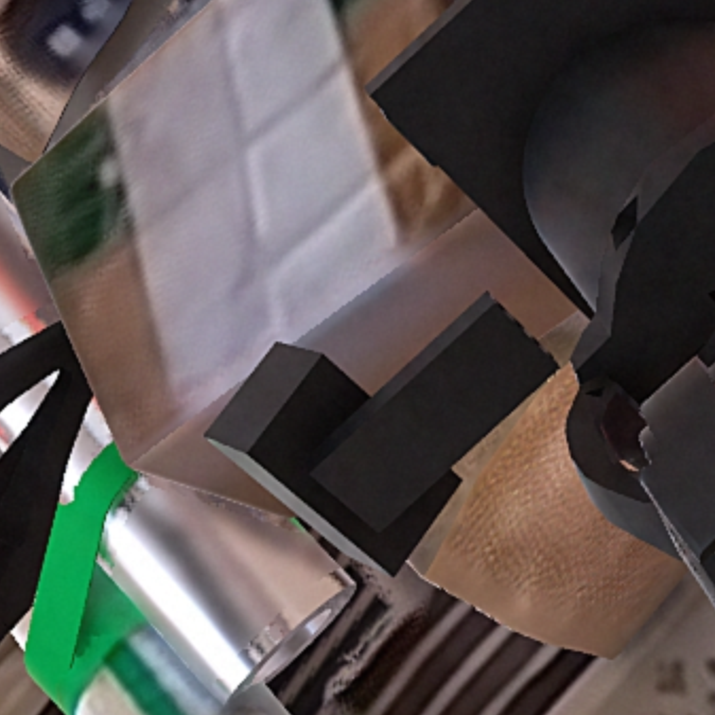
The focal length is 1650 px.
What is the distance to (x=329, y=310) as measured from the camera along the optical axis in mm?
390

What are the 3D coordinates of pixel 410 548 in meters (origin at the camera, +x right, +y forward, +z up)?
(0.011, 0.334, -0.038)

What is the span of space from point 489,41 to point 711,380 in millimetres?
116

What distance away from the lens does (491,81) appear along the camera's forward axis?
0.305 m

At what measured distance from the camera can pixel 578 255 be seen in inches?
11.14

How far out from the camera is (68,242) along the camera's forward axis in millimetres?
450

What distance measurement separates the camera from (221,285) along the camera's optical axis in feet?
1.354

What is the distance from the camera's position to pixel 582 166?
0.926 feet

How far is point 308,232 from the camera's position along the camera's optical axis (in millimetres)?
399

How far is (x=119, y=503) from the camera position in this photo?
57.3 cm

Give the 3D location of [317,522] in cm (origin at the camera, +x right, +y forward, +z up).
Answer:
(-0.8, 33.7, -3.3)

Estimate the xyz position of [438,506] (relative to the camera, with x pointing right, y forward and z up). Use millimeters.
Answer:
(16, 336, -30)

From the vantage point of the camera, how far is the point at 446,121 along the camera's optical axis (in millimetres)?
307

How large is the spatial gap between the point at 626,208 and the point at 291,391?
88 millimetres

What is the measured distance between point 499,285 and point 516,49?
10.5 centimetres

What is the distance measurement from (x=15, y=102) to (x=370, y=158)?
1.386 feet
